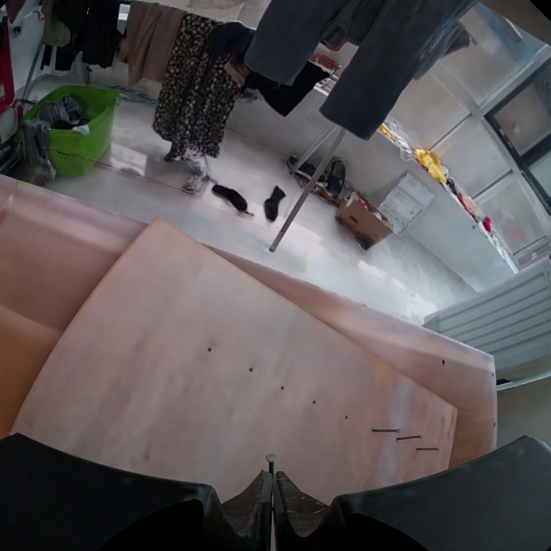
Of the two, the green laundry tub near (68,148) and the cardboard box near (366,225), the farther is the cardboard box.
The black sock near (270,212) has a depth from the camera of 125 centimetres.
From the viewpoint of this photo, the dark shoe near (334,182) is 149 centimetres away.
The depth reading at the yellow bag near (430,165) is 141 centimetres.
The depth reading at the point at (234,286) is 19 centimetres.
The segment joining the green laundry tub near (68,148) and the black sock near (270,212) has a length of 96 centimetres.
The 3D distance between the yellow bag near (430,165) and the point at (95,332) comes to 185 centimetres.
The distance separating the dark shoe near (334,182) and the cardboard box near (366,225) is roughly 33 centimetres.
